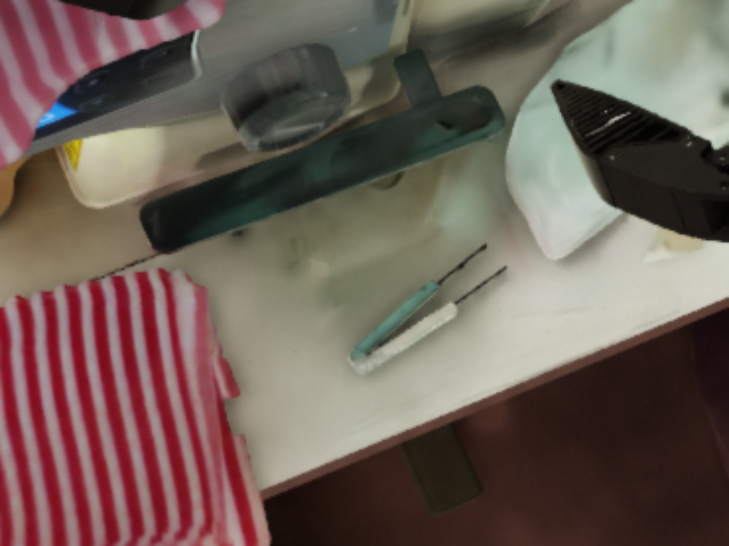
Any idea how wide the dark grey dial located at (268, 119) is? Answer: 2.2 inches.
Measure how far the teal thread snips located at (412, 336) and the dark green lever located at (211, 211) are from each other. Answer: 4.8 inches.
